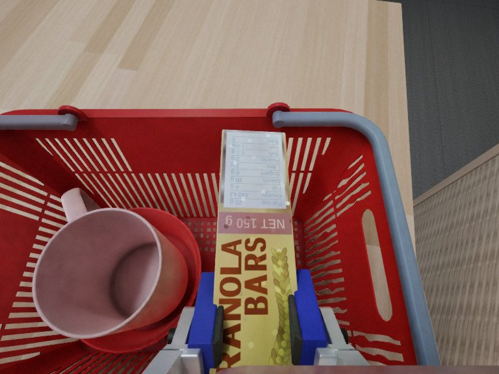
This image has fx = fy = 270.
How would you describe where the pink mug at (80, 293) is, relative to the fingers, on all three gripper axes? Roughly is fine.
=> left 0.14 meters, down 0.07 meters, forward 0.06 meters
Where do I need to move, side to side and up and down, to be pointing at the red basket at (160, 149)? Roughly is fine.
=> left 0.07 meters, up 0.03 meters
